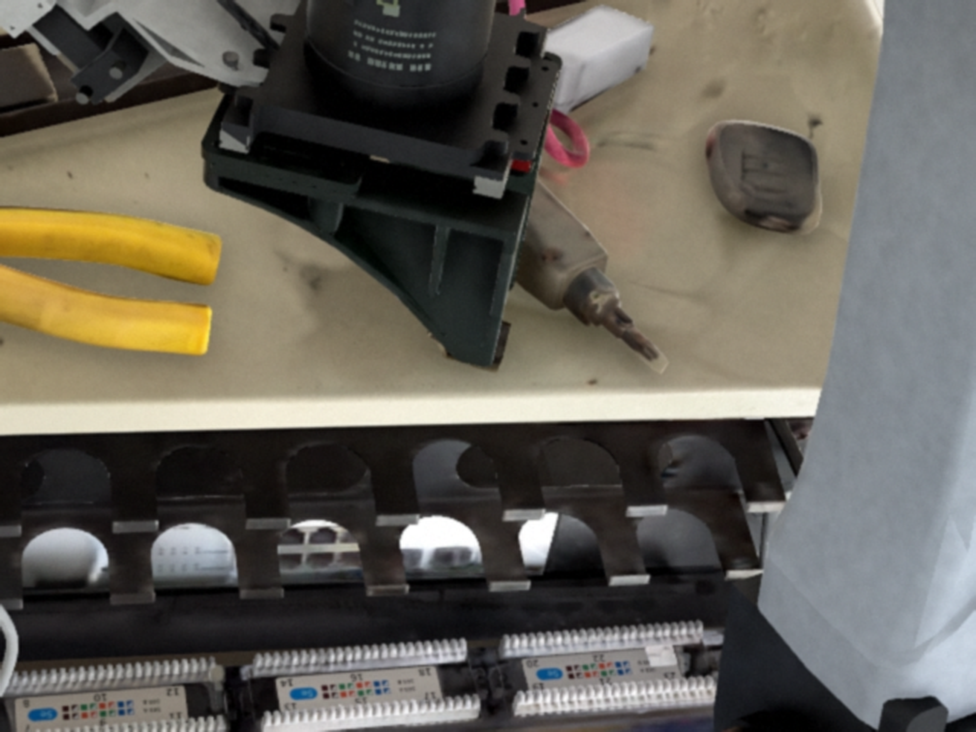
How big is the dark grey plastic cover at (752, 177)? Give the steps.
True size ≈ 4.3 cm
Edges: (709, 177), (818, 177)
Apparent size = 818 − 709 = 109 px
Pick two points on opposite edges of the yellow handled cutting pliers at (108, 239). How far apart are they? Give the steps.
True size ≈ 1.8 cm
Edges: (105, 263), (112, 213)
Apparent size = √((112 − 105)² + (263 − 213)²) = 50 px
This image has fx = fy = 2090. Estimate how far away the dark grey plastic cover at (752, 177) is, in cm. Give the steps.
Depth = focal length × true size / apparent size = 2090 × 4.3 / 109 = 82.4 cm
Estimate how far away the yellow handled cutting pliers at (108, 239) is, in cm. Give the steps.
Depth = focal length × true size / apparent size = 2090 × 1.8 / 50 = 75.2 cm
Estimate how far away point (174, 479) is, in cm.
88.2
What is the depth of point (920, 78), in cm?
38.5
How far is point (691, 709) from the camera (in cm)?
93.7
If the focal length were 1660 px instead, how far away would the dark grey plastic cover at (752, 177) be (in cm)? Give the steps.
Depth = focal length × true size / apparent size = 1660 × 4.3 / 109 = 65.5 cm
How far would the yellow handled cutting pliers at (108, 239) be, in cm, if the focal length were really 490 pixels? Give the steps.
Depth = focal length × true size / apparent size = 490 × 1.8 / 50 = 17.6 cm
